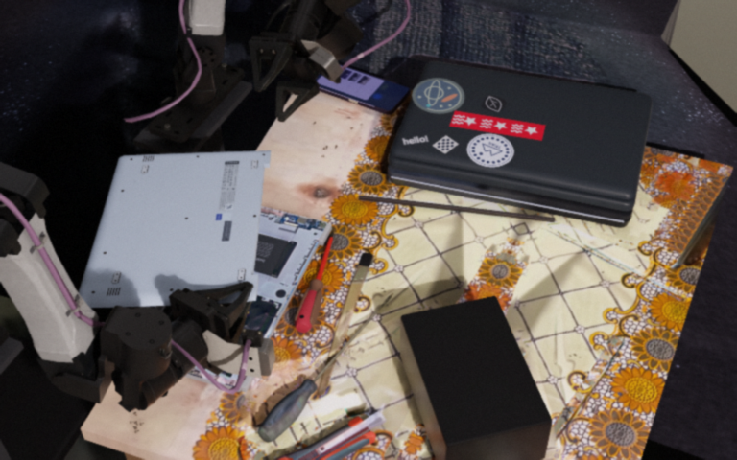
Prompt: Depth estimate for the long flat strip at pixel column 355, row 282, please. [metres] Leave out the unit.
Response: 1.40

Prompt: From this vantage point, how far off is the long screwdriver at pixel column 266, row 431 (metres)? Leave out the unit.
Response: 1.20

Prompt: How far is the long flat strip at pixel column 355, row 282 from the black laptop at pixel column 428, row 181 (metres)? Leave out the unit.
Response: 0.22

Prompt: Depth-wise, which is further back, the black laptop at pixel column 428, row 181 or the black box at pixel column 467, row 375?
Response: black laptop

